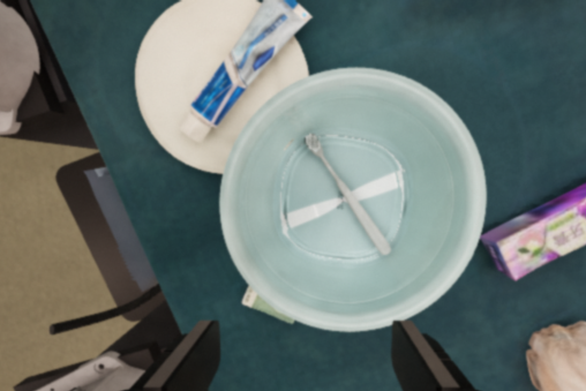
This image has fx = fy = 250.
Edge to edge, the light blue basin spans 256 mm.
